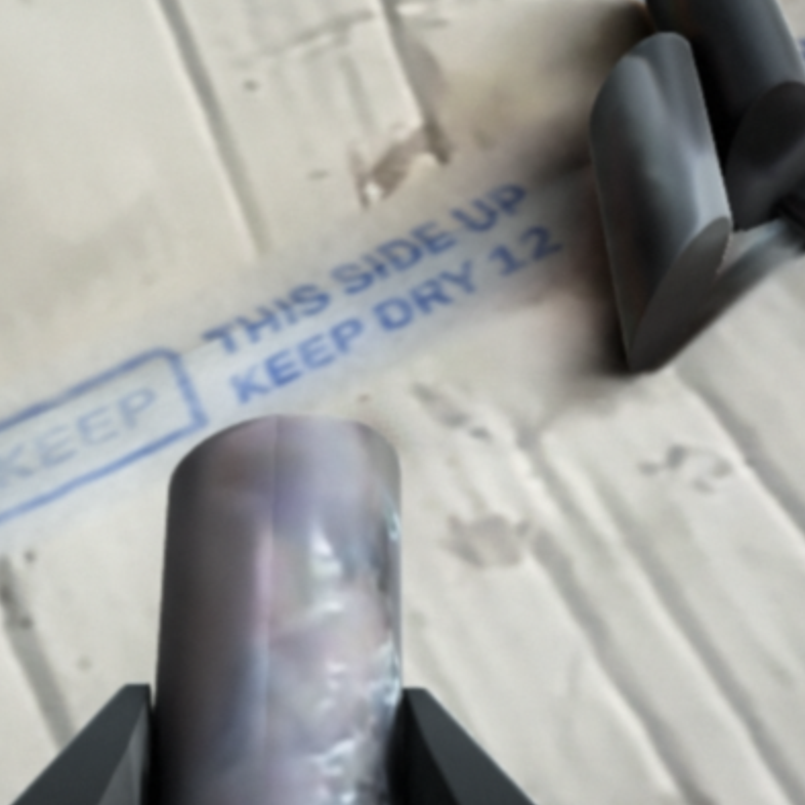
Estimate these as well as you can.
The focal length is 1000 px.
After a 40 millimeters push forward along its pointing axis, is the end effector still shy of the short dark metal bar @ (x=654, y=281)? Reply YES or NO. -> YES
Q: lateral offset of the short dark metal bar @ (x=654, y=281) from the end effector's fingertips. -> 72 millimeters right
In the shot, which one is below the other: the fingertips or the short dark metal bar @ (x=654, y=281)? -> the fingertips
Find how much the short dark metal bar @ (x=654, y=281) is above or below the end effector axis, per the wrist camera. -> 22 millimeters up
